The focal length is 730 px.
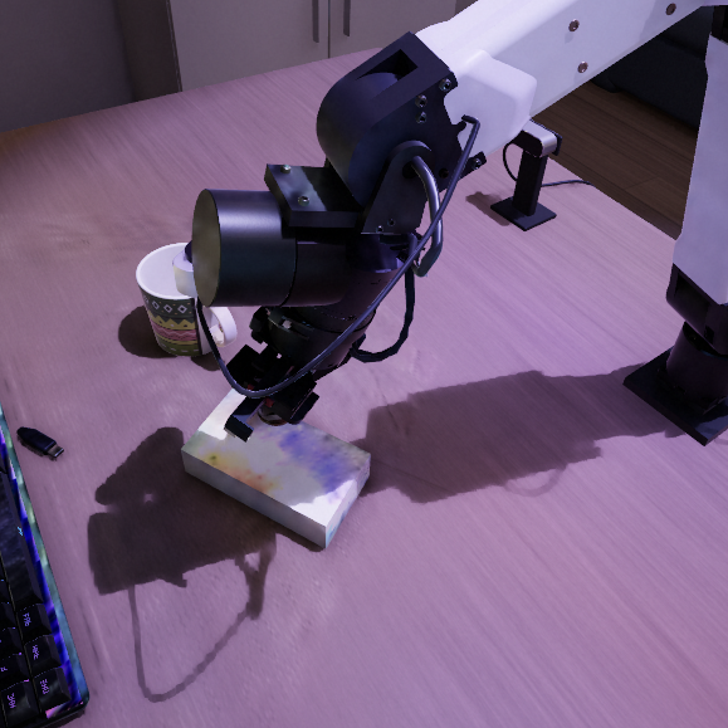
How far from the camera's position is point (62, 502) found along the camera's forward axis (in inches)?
22.76

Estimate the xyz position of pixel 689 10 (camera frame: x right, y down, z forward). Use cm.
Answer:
(16.1, -17.5, 36.0)

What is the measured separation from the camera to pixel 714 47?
1.438 feet

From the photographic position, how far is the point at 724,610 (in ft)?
1.761

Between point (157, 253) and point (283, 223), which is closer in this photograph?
point (283, 223)

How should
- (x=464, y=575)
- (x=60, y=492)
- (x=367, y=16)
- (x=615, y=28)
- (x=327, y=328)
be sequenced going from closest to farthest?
1. (x=615, y=28)
2. (x=327, y=328)
3. (x=464, y=575)
4. (x=60, y=492)
5. (x=367, y=16)

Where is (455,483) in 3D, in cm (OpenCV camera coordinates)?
(7.6, 9.8, 60.6)

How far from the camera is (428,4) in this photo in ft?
7.068

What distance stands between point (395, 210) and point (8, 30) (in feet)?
6.920

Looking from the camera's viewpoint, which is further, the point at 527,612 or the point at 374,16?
the point at 374,16

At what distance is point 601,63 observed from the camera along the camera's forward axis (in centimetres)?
36.2

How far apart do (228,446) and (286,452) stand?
47 millimetres

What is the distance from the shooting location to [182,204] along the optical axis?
0.876 m

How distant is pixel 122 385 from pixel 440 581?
33.5cm

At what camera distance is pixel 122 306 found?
2.438 ft

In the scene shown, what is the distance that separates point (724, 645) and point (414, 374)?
32.7 cm

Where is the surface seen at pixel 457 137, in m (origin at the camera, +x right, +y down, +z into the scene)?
(0.045, -0.110, 0.355)

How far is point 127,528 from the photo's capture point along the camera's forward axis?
564 mm

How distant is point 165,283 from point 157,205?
20.6 cm

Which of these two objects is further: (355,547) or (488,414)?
(488,414)

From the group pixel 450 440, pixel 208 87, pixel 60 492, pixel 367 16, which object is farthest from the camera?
pixel 367 16

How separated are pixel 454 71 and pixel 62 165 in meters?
0.743

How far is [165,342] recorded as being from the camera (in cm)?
68.7
